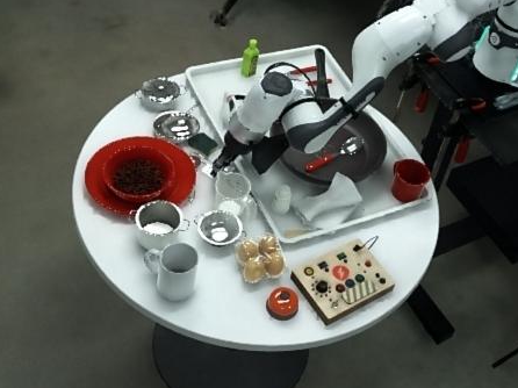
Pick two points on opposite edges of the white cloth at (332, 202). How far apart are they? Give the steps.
Actual size ≈ 15.7 cm
Opposite edges: (303, 224), (355, 186)
Size in pixels = √((355 − 303)² + (224 − 186)²) = 64 px
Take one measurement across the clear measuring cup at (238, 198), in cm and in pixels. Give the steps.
Actual size ≈ 8.3 cm
Opposite edges: (216, 198), (252, 198)
Size in pixels = 252 − 216 = 36 px
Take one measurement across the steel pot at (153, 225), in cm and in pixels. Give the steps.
Actual size ≈ 10.2 cm
Opposite edges: (138, 235), (180, 213)
Size in pixels = √((180 − 138)² + (235 − 213)²) = 47 px
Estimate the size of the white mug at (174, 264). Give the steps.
Actual size ≈ 11.7 cm
Opposite edges: (165, 247), (190, 294)
Size in pixels = √((190 − 165)² + (294 − 247)²) = 53 px
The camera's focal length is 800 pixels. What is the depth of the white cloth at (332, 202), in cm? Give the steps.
Distance = focal length × actual size ÷ size in pixels = 800 × 15.7 ÷ 64 = 196.2 cm
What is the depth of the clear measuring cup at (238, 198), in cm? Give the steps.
Distance = focal length × actual size ÷ size in pixels = 800 × 8.3 ÷ 36 = 184.4 cm
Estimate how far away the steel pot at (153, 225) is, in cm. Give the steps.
Distance = focal length × actual size ÷ size in pixels = 800 × 10.2 ÷ 47 = 173.6 cm
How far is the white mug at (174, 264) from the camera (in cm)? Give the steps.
Distance = focal length × actual size ÷ size in pixels = 800 × 11.7 ÷ 53 = 176.6 cm
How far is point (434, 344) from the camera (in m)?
2.62
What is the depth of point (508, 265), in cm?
294.7
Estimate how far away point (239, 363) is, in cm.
240.1
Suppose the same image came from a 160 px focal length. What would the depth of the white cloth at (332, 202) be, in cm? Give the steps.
Distance = focal length × actual size ÷ size in pixels = 160 × 15.7 ÷ 64 = 39.2 cm
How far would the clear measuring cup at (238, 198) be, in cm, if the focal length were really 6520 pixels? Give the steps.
Distance = focal length × actual size ÷ size in pixels = 6520 × 8.3 ÷ 36 = 1503.2 cm
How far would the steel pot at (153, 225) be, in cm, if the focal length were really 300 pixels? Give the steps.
Distance = focal length × actual size ÷ size in pixels = 300 × 10.2 ÷ 47 = 65.1 cm
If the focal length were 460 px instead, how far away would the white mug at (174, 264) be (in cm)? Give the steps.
Distance = focal length × actual size ÷ size in pixels = 460 × 11.7 ÷ 53 = 101.5 cm
